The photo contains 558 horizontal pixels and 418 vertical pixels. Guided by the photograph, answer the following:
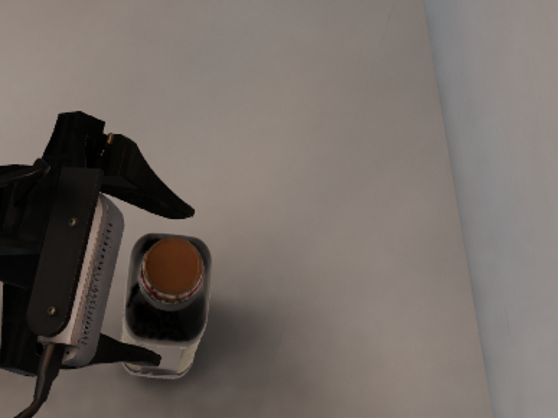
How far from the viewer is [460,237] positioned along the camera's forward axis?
1301mm

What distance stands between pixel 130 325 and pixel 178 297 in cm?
6.1

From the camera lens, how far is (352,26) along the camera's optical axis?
1.325 meters

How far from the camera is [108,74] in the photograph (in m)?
1.302

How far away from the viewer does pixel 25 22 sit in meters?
1.304

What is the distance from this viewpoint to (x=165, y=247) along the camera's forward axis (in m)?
1.033

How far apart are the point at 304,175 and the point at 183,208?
0.785 ft

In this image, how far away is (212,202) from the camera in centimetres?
129.0

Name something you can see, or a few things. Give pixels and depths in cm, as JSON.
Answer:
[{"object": "dark vinegar bottle", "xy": [175, 290], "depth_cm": 102.9}]

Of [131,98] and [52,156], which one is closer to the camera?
[52,156]

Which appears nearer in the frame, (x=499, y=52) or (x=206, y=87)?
(x=499, y=52)

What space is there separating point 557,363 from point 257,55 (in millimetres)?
341

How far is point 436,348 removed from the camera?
4.211ft

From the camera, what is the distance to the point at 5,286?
103.2cm

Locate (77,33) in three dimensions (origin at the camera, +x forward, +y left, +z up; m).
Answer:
(1.305, 0.138, 0.120)

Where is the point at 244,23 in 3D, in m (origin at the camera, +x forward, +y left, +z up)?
(1.318, 0.024, 0.128)

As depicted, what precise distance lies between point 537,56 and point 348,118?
0.898 ft

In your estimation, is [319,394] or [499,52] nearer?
[499,52]
